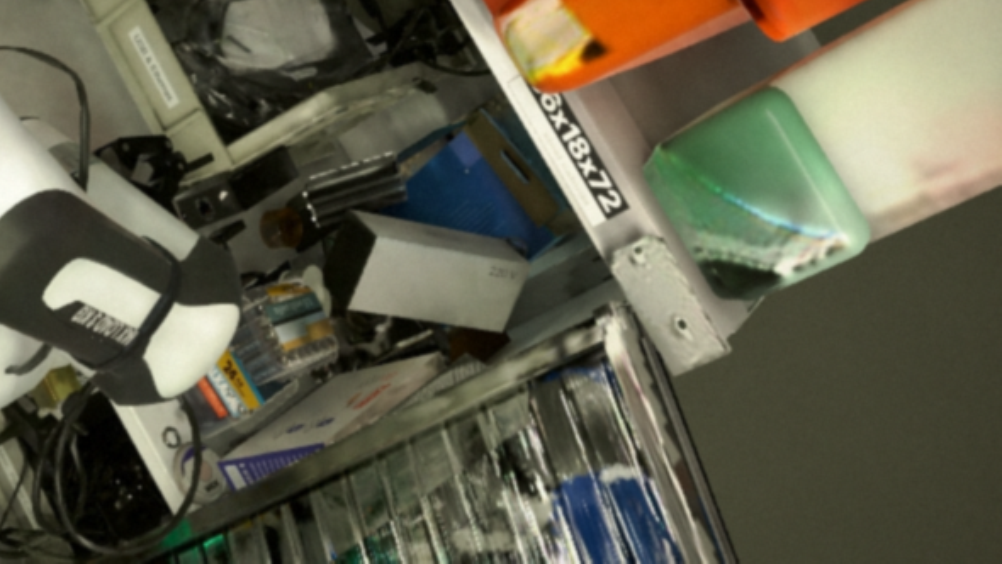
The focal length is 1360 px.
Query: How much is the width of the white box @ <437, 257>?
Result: About 0.076 metres.
